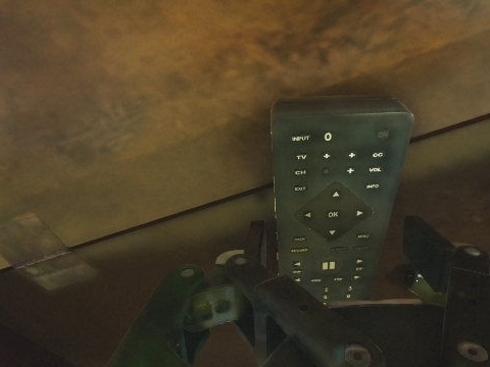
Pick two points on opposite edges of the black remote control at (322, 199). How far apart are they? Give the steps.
Actual size ≈ 5.4 cm
Opposite edges: (274, 201), (394, 197)
Size in the image = √((394 − 274)² + (201 − 197)²) = 120 px
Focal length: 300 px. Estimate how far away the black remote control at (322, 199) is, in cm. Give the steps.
Distance from the camera = focal length × actual size / size in the image = 300 × 5.4 / 120 = 13.5 cm
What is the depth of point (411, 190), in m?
0.169
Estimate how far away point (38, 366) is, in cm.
24.7
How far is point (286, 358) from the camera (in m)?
0.073
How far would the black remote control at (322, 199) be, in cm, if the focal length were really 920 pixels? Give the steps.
Distance from the camera = focal length × actual size / size in the image = 920 × 5.4 / 120 = 41.4 cm
